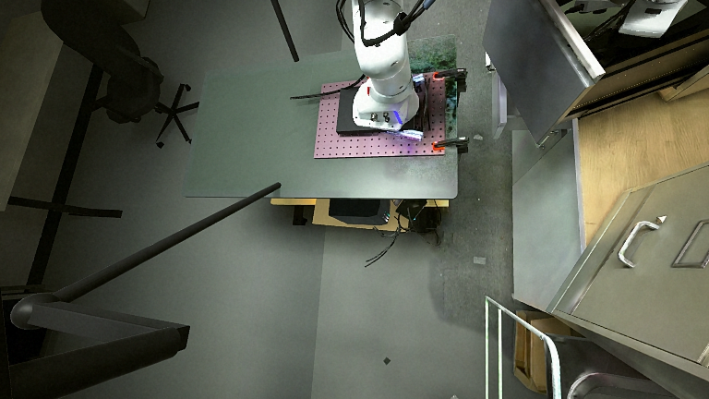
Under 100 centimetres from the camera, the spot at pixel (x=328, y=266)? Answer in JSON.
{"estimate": false}
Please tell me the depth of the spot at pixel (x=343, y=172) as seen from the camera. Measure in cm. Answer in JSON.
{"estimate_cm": 96.3}
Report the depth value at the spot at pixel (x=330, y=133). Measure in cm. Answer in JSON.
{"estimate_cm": 99.9}
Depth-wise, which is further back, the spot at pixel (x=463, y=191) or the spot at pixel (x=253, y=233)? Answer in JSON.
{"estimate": "spot at pixel (x=253, y=233)"}
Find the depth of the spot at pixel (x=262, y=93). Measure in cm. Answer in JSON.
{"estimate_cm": 114.3}
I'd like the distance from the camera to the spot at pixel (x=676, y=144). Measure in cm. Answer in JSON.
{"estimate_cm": 71.5}
